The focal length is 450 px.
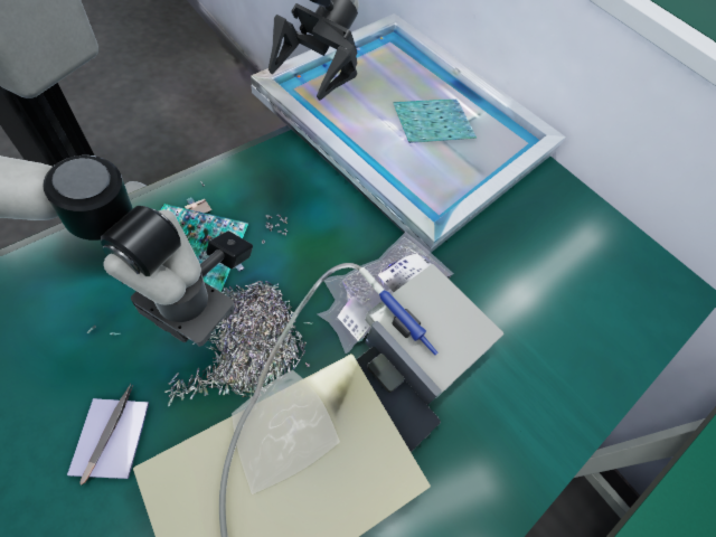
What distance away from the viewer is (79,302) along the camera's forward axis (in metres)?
0.658

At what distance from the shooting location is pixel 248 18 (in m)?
1.883

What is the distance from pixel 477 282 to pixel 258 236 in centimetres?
37.9

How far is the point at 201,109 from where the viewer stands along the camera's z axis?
194.7 centimetres

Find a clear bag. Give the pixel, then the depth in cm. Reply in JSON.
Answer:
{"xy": [289, 427], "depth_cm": 54.1}

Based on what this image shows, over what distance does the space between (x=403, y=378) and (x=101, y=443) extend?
394mm

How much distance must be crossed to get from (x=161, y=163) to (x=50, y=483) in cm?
145.3

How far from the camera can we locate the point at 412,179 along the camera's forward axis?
839mm

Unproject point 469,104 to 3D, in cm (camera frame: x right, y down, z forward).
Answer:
(24.2, -35.6, 97.5)

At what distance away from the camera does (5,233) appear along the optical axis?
1522mm

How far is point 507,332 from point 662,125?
46.7 cm

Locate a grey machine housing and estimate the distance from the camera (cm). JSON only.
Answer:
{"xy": [429, 355], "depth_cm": 62.1}

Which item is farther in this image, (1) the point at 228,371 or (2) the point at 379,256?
(2) the point at 379,256

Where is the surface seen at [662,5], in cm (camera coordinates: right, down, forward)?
(94.0, -81.3, 138.4)

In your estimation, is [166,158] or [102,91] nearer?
[166,158]

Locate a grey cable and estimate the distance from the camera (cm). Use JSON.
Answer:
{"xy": [222, 512], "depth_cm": 47.3}

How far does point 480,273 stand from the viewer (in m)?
0.778

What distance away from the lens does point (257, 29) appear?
1.864 meters

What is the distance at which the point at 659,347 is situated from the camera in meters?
0.749
